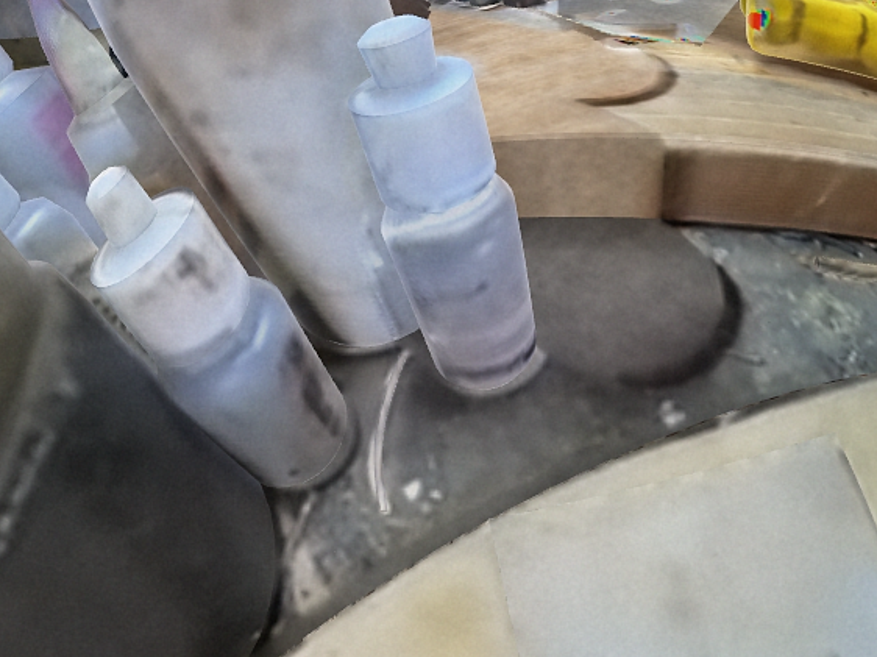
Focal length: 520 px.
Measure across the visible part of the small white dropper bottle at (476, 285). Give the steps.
True size ≈ 2.1 cm
Endpoints: (412, 305), (526, 271)
Size in the image = √((526 - 412)² + (305 - 271)²) = 119 px
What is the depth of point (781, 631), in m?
0.06
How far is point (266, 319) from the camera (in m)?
0.08
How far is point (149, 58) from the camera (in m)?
0.05
